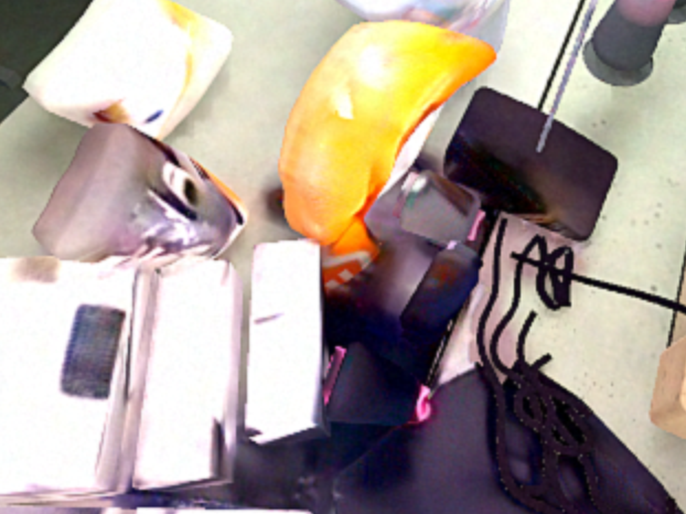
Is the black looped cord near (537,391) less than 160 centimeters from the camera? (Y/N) Y.
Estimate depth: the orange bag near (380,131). Approximately 60.4 centimeters.
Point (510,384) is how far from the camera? Approximately 68.8 centimeters.
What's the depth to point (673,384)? Approximately 57.7 centimeters.
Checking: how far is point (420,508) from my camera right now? Approximately 63.7 centimeters.
